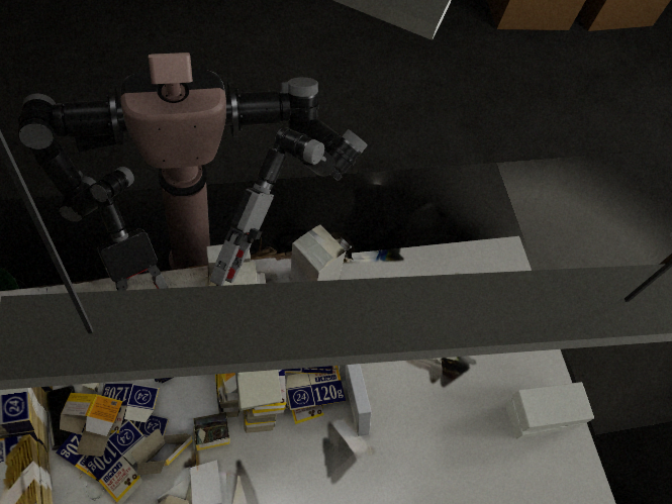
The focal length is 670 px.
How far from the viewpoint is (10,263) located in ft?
9.878

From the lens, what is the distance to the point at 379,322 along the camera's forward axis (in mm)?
982

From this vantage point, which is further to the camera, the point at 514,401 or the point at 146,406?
the point at 514,401

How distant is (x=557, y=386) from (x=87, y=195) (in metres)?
1.570

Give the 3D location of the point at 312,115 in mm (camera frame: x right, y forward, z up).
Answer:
(-73, 2105, 430)

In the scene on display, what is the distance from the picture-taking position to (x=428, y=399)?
2193mm

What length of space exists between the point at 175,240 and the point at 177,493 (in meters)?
0.992

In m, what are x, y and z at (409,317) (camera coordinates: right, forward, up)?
(0.109, 0.992, -0.097)

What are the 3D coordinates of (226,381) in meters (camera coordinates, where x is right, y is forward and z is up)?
(-0.311, 1.921, -0.369)

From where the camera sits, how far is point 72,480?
1935mm

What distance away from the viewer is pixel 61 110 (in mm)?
1933

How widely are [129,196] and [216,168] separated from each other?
449mm

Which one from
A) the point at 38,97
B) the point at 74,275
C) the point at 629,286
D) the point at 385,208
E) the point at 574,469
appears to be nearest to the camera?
the point at 629,286

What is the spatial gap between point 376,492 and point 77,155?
2.262 meters

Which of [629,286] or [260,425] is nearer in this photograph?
[629,286]

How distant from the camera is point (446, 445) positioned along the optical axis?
212.7 centimetres

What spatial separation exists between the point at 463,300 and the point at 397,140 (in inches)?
107.19

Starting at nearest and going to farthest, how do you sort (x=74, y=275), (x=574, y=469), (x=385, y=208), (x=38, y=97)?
(x=38, y=97), (x=574, y=469), (x=74, y=275), (x=385, y=208)

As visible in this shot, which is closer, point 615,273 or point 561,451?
point 615,273

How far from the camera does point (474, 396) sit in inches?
87.36

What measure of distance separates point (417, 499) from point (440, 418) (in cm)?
26.3

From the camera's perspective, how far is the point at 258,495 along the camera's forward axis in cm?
198.2

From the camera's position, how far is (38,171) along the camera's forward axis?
10.682 feet
